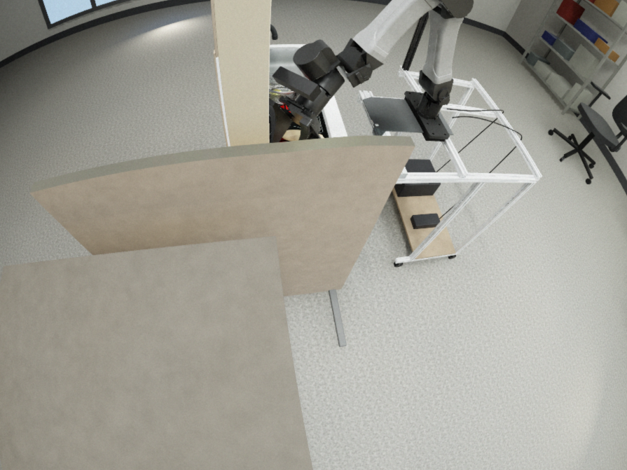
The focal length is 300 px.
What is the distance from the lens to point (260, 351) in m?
0.468

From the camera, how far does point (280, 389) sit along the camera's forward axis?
442mm

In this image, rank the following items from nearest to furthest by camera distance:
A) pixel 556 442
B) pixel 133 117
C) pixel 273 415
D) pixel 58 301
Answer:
pixel 273 415, pixel 58 301, pixel 556 442, pixel 133 117

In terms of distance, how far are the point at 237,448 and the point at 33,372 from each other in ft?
1.497

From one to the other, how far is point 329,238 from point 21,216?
6.217ft

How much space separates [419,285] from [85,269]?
1250 millimetres

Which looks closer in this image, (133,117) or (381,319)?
(381,319)

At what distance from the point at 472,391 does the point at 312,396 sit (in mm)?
713

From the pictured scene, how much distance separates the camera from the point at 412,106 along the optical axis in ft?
2.547

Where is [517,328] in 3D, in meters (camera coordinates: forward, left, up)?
(1.221, -1.034, -0.471)

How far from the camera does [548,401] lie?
3.402 feet

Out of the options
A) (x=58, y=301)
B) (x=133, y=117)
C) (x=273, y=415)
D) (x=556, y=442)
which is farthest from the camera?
(x=133, y=117)

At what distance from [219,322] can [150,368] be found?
154mm

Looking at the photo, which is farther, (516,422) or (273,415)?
(516,422)

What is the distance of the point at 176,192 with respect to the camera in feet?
1.771

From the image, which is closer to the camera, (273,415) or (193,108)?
(273,415)

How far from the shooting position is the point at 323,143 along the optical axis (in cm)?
51.2

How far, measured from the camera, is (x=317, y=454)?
0.918 m

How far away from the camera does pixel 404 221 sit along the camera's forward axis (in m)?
1.331

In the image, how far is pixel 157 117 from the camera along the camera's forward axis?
1635mm

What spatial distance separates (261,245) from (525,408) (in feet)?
4.824

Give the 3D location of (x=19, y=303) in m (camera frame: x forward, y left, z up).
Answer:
(0.429, 0.664, -0.148)

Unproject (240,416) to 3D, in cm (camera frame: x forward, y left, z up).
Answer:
(41.4, 12.1, -29.3)
